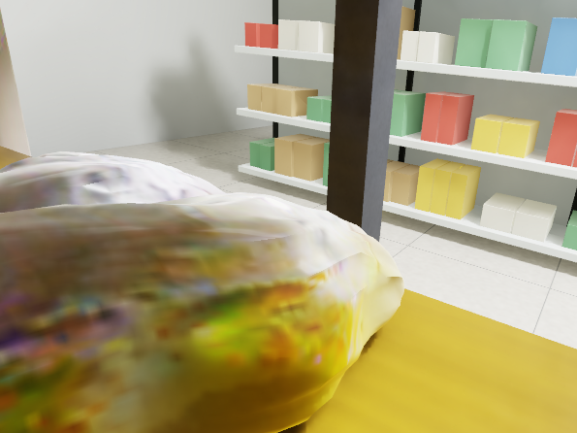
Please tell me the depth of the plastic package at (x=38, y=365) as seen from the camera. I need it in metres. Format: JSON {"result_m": 0.090}
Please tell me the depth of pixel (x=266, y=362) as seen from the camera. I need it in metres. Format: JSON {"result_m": 0.105}
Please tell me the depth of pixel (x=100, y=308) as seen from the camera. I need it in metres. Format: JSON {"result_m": 0.094}
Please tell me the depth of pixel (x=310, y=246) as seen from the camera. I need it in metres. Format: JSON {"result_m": 0.116}
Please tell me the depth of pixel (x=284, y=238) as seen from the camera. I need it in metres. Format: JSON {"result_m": 0.109}
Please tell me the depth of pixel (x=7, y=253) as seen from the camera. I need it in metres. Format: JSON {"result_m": 0.097}
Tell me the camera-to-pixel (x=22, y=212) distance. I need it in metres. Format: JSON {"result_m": 0.112}
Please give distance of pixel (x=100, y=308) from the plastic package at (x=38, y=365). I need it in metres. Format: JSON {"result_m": 0.014}
